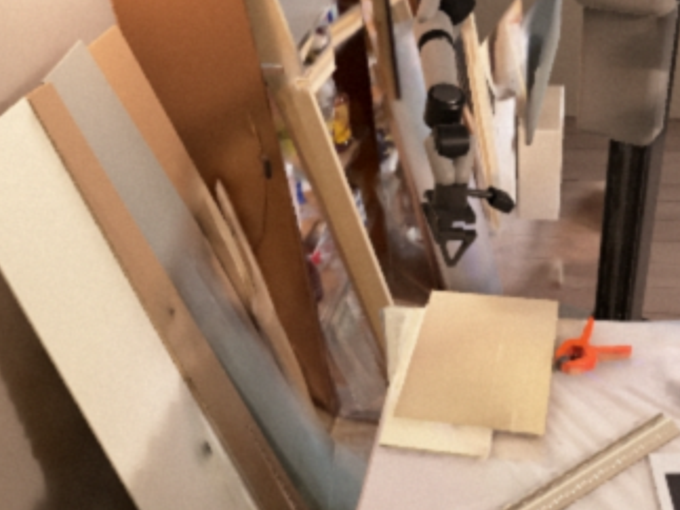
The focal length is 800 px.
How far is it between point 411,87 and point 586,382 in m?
1.337

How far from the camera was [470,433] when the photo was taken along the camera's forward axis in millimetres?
1077

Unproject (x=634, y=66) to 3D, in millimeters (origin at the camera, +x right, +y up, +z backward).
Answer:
(576, 369, -1514)

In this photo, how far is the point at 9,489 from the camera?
149.0cm

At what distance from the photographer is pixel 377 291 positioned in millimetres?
2014

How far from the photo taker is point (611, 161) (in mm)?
1786

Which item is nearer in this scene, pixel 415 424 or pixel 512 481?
pixel 512 481

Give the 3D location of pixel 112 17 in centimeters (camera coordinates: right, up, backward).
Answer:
(-47.8, 50.2, -174.7)

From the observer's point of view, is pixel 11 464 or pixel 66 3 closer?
pixel 11 464

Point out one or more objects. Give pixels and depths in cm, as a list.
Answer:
- cream board (415, 437): 108.4 cm
- long tan sheet (287, 350): 212.2 cm
- beige board (447, 382): 115.4 cm

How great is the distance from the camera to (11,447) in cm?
149.0

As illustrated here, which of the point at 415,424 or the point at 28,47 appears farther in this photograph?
the point at 28,47

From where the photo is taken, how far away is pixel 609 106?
1.593m

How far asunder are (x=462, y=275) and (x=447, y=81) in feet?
4.374

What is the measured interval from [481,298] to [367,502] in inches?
16.65

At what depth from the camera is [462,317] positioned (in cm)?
126.8

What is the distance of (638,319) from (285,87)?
1111 millimetres

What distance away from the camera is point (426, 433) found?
1088 mm
